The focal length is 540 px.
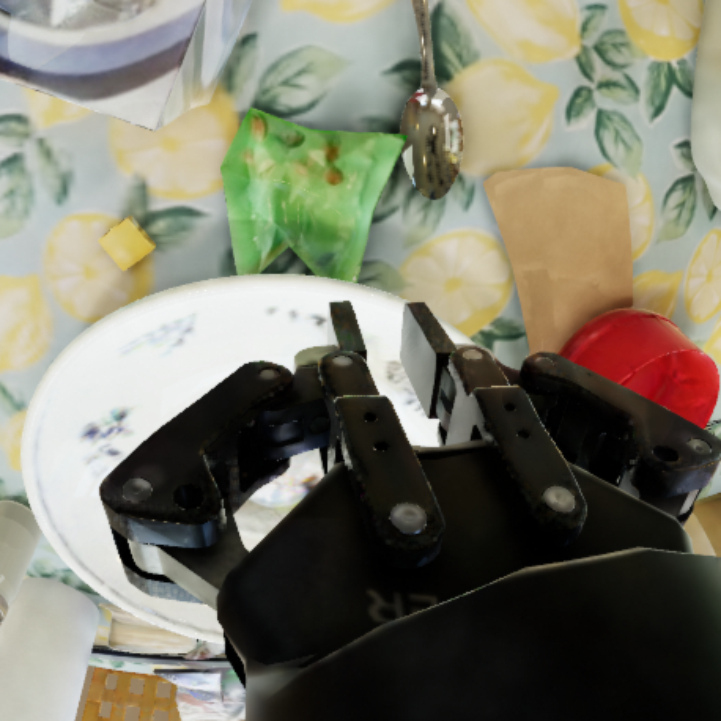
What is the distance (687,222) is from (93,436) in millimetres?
442

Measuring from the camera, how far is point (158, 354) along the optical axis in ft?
0.998

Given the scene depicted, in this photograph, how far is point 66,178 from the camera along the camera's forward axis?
268 millimetres

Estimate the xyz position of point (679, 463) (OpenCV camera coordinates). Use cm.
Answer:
(6.6, 2.3, 9.8)

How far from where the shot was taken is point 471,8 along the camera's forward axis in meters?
0.250

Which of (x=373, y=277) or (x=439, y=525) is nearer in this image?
(x=439, y=525)

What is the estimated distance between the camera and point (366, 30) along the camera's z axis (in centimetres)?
25.0

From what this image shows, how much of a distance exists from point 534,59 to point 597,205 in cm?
10.2

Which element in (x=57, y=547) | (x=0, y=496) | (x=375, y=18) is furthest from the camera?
(x=0, y=496)

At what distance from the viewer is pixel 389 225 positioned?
310mm

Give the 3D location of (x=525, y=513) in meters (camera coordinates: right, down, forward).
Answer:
(0.028, 0.026, 0.085)

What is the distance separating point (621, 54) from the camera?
0.889 feet

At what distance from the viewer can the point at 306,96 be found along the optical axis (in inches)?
10.46

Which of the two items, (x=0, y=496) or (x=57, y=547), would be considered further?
(x=0, y=496)

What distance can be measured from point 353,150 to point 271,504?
26.7 cm

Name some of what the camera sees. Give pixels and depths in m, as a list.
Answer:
- green packet (276, 159): 0.270 m
- spoon (432, 126): 0.280 m
- brown paper (537, 224): 0.315 m

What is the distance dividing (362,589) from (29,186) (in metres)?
0.307

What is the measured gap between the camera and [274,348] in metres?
0.326
